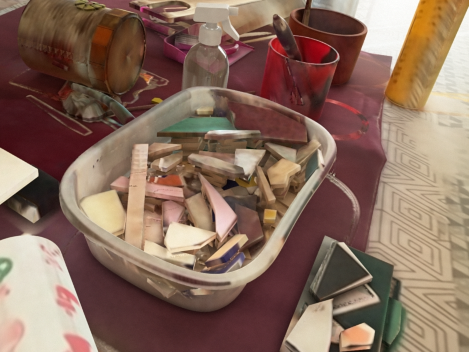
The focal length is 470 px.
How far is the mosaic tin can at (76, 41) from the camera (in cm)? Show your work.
True size ≈ 16.3 cm
Endpoints: (18, 26), (144, 60)
Apparent size = √((144 − 18)² + (60 − 26)²) = 131 px
Distance from the camera = focal length × true size / apparent size = 470 × 16.3 / 131 = 58.5 cm
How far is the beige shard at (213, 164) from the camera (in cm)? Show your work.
True size ≈ 6.0 cm
Endpoints: (188, 156), (244, 174)
Apparent size = √((244 − 188)² + (174 − 156)²) = 59 px
Distance from the camera = focal length × true size / apparent size = 470 × 6.0 / 59 = 47.8 cm
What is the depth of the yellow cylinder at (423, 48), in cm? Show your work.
True size ≈ 6.6 cm
Endpoints: (404, 39), (445, 58)
Apparent size = √((445 − 404)² + (58 − 39)²) = 45 px
Distance from the camera = focal length × true size / apparent size = 470 × 6.6 / 45 = 68.9 cm
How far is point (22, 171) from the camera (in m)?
0.415
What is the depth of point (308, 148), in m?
0.517
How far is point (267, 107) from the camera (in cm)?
55.9
